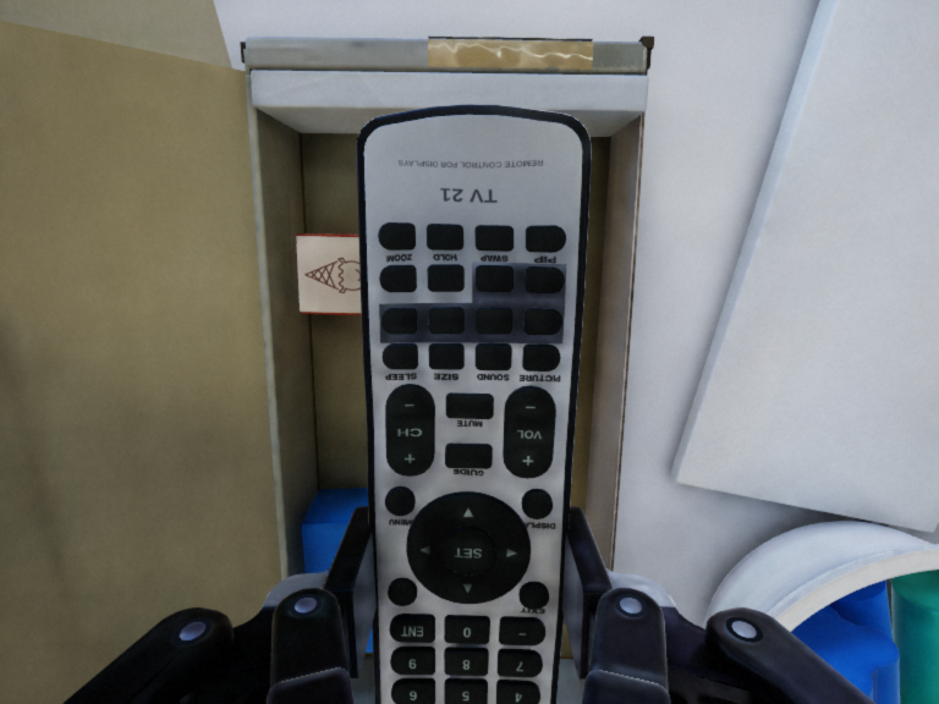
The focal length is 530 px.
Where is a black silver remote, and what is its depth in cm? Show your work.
Pixel: (476, 432)
Opposite edges: (365, 403), (576, 403)
Apparent size = 576 − 365 = 211 px
Actual size ≈ 4.8 cm
Depth = focal length × actual size / apparent size = 530 × 4.8 / 211 = 12.1 cm
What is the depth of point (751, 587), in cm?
21.5
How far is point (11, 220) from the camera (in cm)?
12.5
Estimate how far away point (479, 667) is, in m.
0.137
